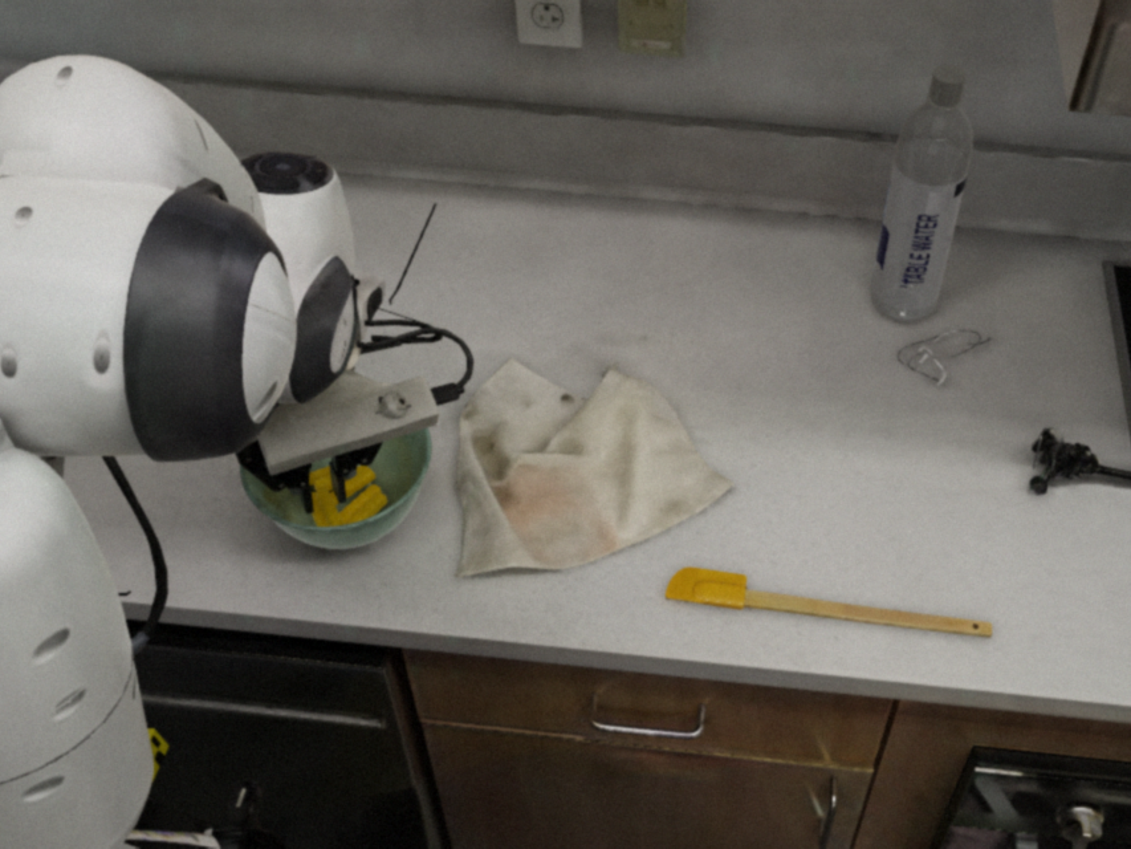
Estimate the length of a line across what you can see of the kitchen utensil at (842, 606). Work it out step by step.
Actual size ≈ 28.8 cm
Endpoints: (669, 581), (991, 629)
Size in the image = √((991 − 669)² + (629 − 581)²) = 326 px
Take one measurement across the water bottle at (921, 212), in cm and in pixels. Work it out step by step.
Actual size ≈ 7.1 cm
Endpoints: (885, 205), (955, 220)
Size in the image = √((955 − 885)² + (220 − 205)²) = 72 px
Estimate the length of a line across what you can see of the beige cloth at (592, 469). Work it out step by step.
Actual size ≈ 24.9 cm
Endpoints: (456, 466), (717, 473)
Size in the image = √((717 − 456)² + (473 − 466)²) = 261 px
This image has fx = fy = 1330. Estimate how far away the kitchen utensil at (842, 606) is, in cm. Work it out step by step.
Distance = focal length × actual size / size in the image = 1330 × 28.8 / 326 = 117.5 cm
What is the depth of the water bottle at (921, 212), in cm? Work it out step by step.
Distance = focal length × actual size / size in the image = 1330 × 7.1 / 72 = 131.2 cm
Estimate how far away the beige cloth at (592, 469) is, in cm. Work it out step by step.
Distance = focal length × actual size / size in the image = 1330 × 24.9 / 261 = 126.9 cm
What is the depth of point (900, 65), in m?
1.414
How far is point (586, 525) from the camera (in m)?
1.238
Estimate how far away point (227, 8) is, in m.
1.447
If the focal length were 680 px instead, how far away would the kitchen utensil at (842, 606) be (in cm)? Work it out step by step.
Distance = focal length × actual size / size in the image = 680 × 28.8 / 326 = 60.1 cm
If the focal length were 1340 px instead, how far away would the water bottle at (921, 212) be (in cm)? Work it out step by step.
Distance = focal length × actual size / size in the image = 1340 × 7.1 / 72 = 132.1 cm
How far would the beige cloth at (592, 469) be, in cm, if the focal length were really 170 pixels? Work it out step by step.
Distance = focal length × actual size / size in the image = 170 × 24.9 / 261 = 16.2 cm
